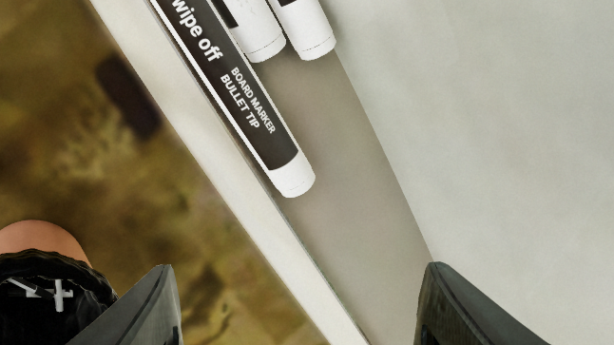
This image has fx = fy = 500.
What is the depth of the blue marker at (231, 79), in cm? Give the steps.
Real size ≈ 1.7 cm
Opposite edges: (211, 93), (251, 67)
Apparent size = √((251 - 211)² + (93 - 67)²) = 48 px
Depth = focal length · real size / apparent size = 500 · 1.7 / 48 = 17.7 cm
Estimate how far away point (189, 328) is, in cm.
111.8
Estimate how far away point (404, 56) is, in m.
0.17
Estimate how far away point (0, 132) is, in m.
0.86
